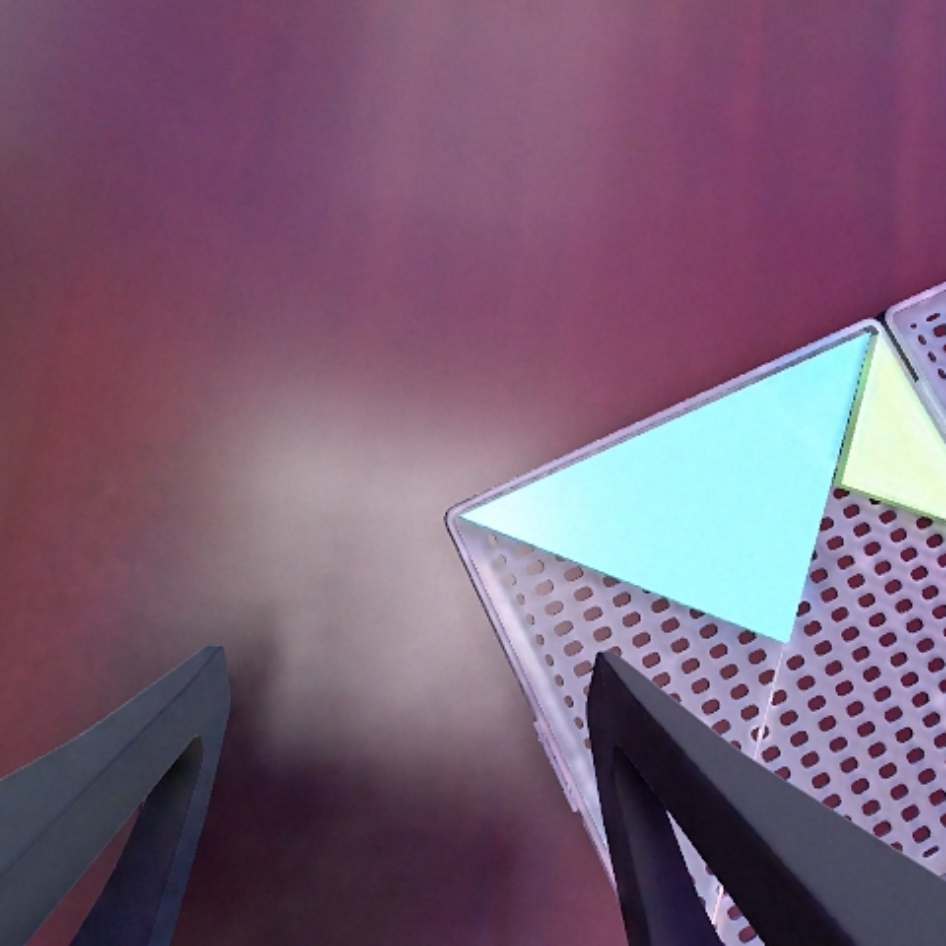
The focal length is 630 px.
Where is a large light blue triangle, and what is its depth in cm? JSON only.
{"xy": [676, 527], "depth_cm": 17.8}
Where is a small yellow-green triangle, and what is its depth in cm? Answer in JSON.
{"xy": [883, 450], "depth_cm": 18.5}
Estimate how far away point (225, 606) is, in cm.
17.3
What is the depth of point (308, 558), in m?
0.176
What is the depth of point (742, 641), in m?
0.179
